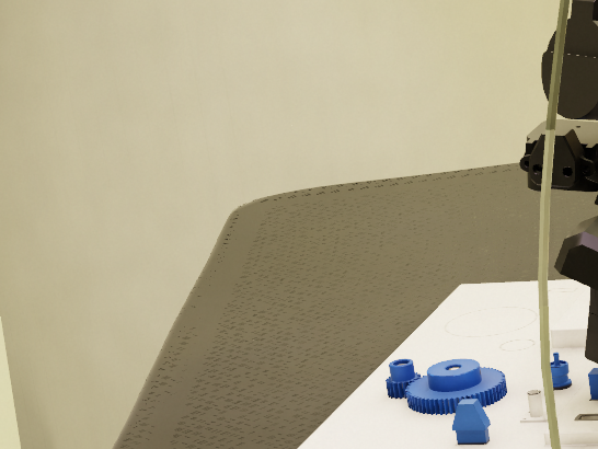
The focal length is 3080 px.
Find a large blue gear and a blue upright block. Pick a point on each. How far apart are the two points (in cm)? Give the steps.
Large blue gear: at (437, 399), depth ≈ 189.9 cm
Blue upright block: at (473, 415), depth ≈ 183.0 cm
Offset across the image ≈ 2.3 cm
Depth offset = 189.9 − 183.0 = 6.9 cm
Distance = √(offset across the image² + depth offset²) = √(2.3² + 6.9²) = 7.3 cm
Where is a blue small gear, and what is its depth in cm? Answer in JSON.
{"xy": [403, 371], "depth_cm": 193.8}
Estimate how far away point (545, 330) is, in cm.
114.3
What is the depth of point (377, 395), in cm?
195.5
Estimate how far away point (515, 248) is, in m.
2.26
